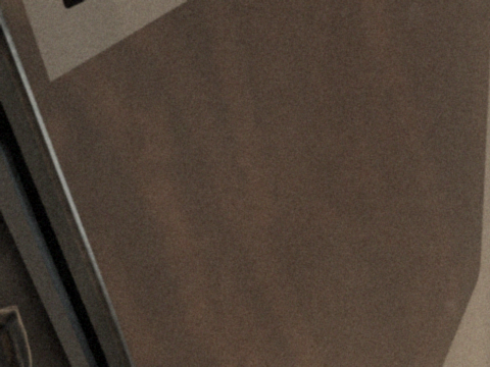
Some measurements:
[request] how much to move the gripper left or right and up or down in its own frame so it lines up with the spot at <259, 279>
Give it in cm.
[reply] 1.6 centimeters to the left, 1.7 centimeters down.
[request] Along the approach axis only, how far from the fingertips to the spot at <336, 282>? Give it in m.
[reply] 0.070 meters.
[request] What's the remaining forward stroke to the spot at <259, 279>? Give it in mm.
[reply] 39 millimeters.
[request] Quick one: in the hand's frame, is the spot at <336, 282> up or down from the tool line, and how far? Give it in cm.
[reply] 4.0 centimeters down.
